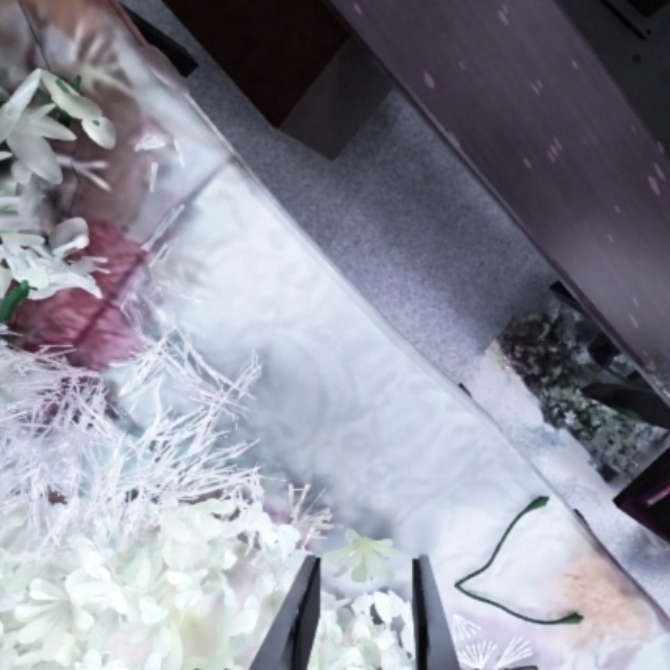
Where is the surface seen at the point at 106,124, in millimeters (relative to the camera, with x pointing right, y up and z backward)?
(-67, 65, -133)

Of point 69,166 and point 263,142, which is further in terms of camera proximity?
point 263,142

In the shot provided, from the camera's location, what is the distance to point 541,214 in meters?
0.401

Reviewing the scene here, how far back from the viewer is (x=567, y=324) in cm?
92.8

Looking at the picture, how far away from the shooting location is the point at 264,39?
16.65 inches

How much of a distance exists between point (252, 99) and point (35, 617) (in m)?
0.446

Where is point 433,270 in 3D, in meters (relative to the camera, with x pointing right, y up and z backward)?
(0.247, 0.159, -0.957)

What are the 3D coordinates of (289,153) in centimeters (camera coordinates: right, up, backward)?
(-8.9, 40.9, -91.6)

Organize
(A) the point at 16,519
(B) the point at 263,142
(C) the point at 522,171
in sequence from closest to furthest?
(A) the point at 16,519 → (C) the point at 522,171 → (B) the point at 263,142

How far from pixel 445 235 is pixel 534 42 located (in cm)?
58.1

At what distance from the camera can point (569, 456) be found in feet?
3.524

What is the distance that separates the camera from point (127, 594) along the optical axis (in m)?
0.188

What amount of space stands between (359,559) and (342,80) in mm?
539

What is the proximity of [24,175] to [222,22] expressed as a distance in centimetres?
39.8

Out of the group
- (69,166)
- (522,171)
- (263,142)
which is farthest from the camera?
(263,142)

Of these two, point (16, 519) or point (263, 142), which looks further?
point (263, 142)

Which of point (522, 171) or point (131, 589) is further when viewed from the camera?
point (522, 171)

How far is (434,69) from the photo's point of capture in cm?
37.2

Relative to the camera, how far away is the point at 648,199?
0.380 m

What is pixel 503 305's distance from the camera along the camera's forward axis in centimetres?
96.1

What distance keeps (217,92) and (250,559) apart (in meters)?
0.952

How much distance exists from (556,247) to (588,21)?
0.424 metres

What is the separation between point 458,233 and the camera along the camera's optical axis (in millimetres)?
919
